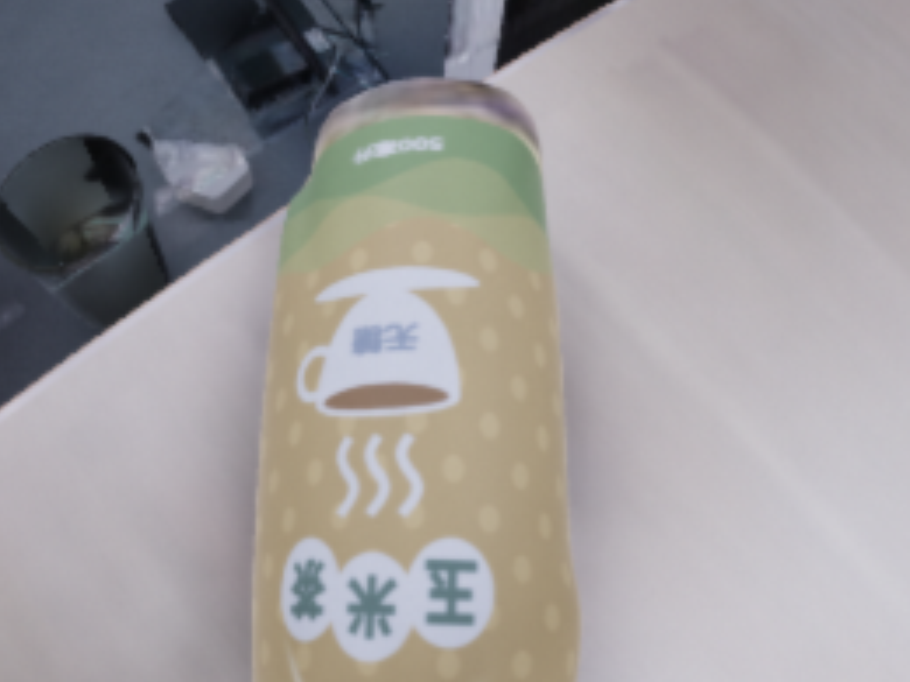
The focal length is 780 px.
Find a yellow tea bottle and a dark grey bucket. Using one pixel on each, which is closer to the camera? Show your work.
Yellow tea bottle: at (376, 568), depth ≈ 13.4 cm
Dark grey bucket: at (82, 215), depth ≈ 92.6 cm
Compare the depths: 13.4 < 92.6
Closer: yellow tea bottle
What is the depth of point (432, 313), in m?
0.155
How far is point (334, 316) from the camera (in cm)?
16.2
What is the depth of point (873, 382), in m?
0.214
